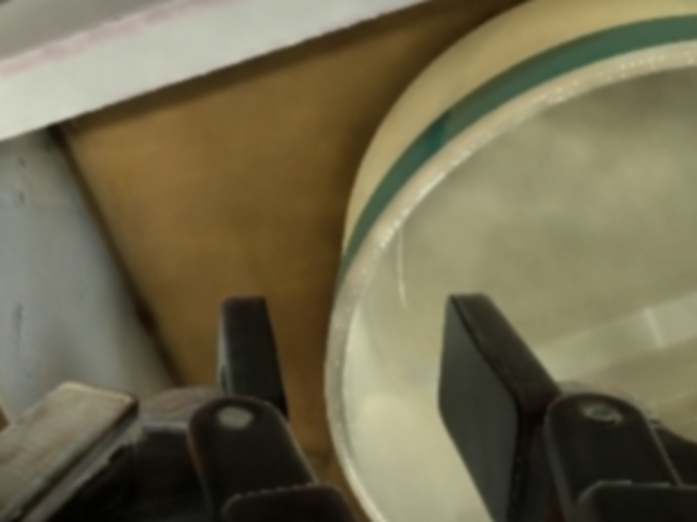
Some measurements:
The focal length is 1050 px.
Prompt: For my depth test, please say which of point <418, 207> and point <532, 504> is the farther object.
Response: point <418, 207>

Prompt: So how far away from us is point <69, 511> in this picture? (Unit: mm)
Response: 108

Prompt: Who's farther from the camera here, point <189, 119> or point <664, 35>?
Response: point <189, 119>

